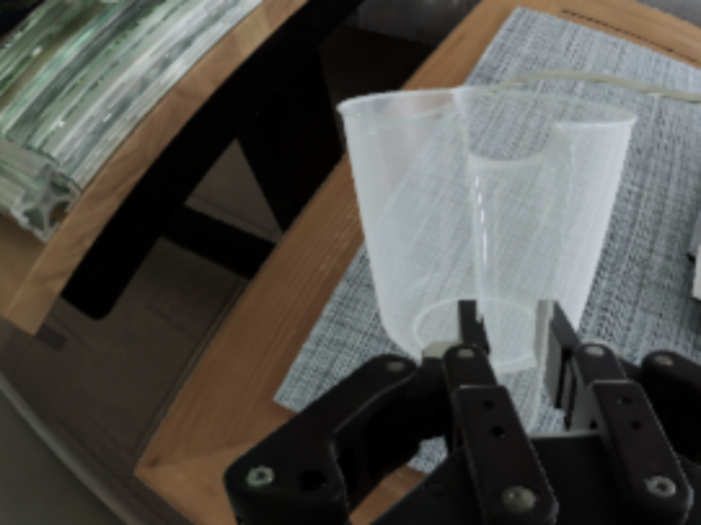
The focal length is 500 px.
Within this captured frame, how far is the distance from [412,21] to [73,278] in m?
0.84

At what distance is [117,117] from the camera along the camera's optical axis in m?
0.29

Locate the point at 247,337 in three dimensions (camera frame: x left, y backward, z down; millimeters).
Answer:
(69, -326, 48)

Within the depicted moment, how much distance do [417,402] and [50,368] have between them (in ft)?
4.09

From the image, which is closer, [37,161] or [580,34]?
[37,161]

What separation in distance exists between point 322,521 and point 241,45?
14.15 inches

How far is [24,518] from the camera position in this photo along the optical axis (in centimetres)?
57.5

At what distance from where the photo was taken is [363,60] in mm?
1386

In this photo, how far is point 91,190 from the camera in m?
0.29

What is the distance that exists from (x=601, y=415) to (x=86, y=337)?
1231mm

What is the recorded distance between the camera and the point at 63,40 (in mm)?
394

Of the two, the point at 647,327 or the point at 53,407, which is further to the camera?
the point at 53,407

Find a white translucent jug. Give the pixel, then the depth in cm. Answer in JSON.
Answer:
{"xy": [461, 228], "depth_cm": 17.9}

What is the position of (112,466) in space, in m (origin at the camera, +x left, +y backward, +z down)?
(0.524, -0.929, 0.413)

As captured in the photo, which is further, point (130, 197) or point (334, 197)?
point (334, 197)

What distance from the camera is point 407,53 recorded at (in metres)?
1.38

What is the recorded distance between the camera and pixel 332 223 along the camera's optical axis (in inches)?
14.10

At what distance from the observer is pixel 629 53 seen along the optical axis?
40.4 cm
